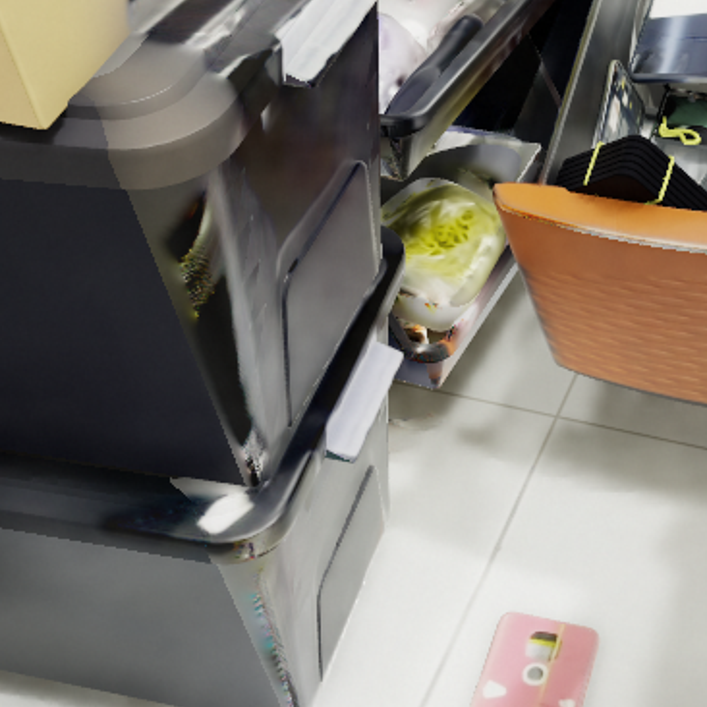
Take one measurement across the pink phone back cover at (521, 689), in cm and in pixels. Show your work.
Real size ≈ 7.8 cm
Endpoints: (479, 678), (583, 706)
Size in pixels = √((583 - 479)² + (706 - 678)²) = 108 px
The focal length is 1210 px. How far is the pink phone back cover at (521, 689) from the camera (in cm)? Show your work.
Depth = focal length · real size / size in pixels = 1210 · 7.8 / 108 = 87.4 cm
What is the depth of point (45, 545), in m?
0.74
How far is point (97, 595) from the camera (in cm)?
78.0
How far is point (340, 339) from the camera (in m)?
0.76
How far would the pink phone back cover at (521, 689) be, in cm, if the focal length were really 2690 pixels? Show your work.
Depth = focal length · real size / size in pixels = 2690 · 7.8 / 108 = 194.3 cm
